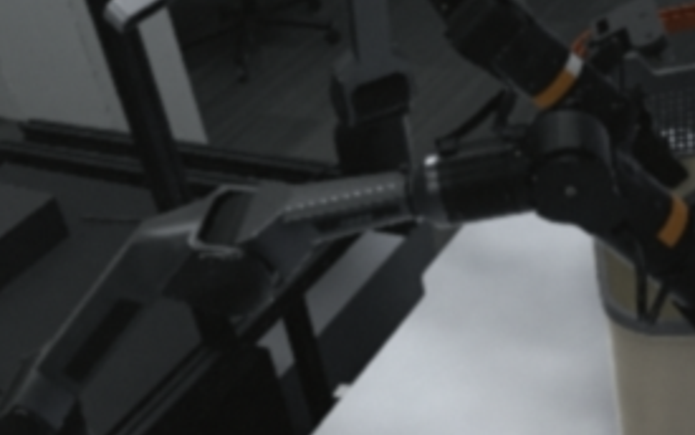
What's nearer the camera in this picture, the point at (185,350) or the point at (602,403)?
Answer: The point at (602,403).
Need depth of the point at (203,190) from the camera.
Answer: The point at (203,190) sits about 1612 mm away.
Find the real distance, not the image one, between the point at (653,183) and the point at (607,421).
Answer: The distance is about 377 mm.
